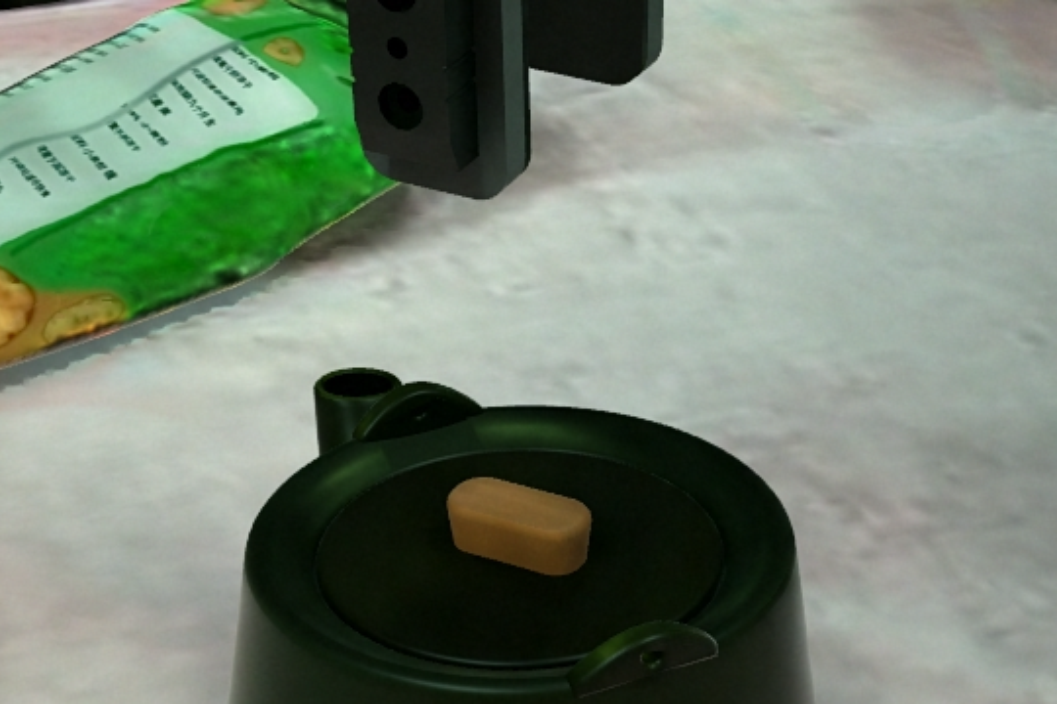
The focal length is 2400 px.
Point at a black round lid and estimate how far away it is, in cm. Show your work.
Position in the image: (427, 587)
Edge pixels: (315, 560), (723, 560)
Size in the image = 723 − 315 = 408 px
True size ≈ 5.9 cm
Distance from the camera = focal length × true size / size in the image = 2400 × 5.9 / 408 = 34.7 cm
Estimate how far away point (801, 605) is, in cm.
34.6
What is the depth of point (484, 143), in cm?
30.6
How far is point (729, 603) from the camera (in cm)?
33.2
